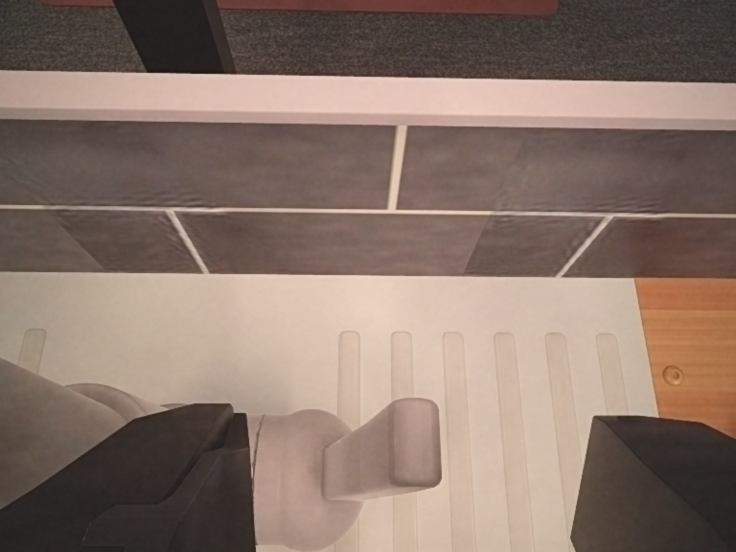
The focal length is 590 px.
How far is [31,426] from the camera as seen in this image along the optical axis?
0.261 ft

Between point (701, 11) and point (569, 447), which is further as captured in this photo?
point (701, 11)

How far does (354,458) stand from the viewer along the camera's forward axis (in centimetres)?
10.3

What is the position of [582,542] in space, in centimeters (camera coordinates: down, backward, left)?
(3.3, -7.3, -2.6)

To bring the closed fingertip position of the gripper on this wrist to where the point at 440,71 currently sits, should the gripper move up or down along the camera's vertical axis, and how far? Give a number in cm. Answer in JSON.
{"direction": "up", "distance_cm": 34.1}

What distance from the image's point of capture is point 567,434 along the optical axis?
0.19 m

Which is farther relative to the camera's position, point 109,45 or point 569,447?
point 109,45

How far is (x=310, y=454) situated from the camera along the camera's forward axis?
134 mm

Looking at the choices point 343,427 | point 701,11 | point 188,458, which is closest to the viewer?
point 188,458

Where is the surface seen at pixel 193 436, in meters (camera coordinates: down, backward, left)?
(0.017, -0.061, 0.018)

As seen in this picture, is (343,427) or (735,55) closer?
(343,427)

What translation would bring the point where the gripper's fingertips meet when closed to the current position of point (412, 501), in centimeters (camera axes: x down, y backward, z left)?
(4.4, -11.1, -0.8)

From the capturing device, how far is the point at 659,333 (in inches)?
8.20

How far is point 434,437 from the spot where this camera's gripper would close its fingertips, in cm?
0.7

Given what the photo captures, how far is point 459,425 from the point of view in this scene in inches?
7.65

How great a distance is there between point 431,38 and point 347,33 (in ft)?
0.44

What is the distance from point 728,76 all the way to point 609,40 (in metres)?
0.19

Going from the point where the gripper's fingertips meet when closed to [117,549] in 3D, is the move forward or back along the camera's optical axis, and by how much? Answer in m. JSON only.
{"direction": "back", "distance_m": 0.031}

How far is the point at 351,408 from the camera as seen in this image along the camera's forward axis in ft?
0.64

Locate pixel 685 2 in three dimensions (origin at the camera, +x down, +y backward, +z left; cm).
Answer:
(-45.2, -97.8, -52.4)

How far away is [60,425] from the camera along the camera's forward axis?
0.09 meters

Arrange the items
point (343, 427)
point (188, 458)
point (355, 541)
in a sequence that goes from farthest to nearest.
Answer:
point (355, 541)
point (343, 427)
point (188, 458)

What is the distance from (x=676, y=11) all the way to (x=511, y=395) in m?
1.01

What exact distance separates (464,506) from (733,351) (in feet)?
0.36

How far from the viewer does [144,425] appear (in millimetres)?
64

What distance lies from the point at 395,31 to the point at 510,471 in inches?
34.50
